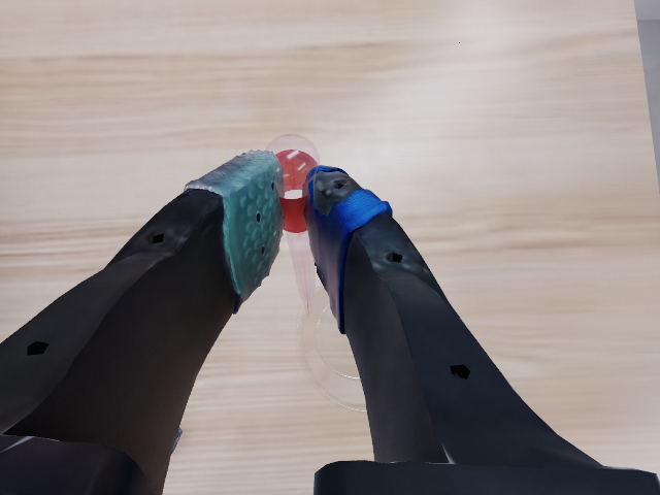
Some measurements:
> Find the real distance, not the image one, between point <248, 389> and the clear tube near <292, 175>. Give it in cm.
28.4 centimetres
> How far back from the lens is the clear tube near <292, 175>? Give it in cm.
10.0 centimetres
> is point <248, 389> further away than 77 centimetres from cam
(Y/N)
N
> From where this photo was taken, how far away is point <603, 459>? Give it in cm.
34.6 centimetres
